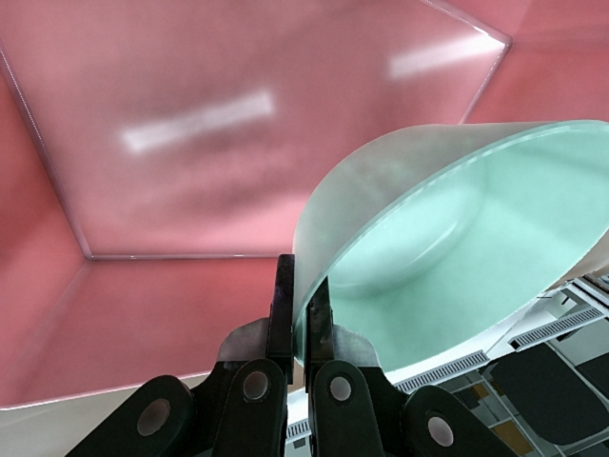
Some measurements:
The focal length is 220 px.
distance from camera to the point at <357, 318> (inches): 5.0
depth at the point at <313, 439> (inches): 2.3
depth difference (the point at <211, 239> farther than the point at <248, 170>) (inches): 1.2
distance from camera to the point at <464, 171> (inches): 4.1
d_depth(the point at <297, 384>, the point at <444, 220>) (inches): 14.0
direct distance the point at <357, 318>–the point at <248, 170> (inches): 5.1
